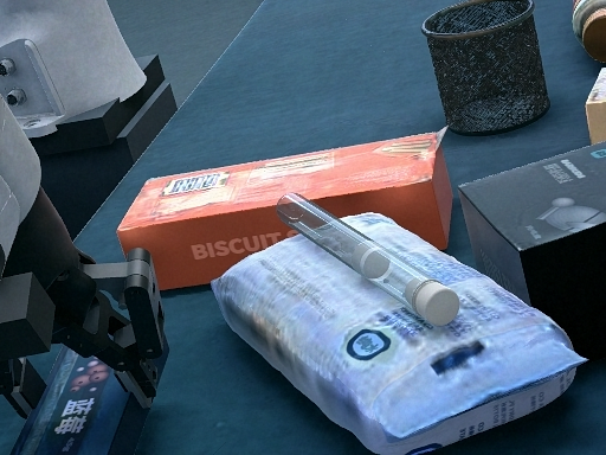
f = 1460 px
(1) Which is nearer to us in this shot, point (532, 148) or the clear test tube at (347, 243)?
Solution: clear test tube at (347, 243)
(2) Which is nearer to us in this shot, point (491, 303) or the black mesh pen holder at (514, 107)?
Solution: point (491, 303)
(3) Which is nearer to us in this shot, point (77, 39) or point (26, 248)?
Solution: point (26, 248)
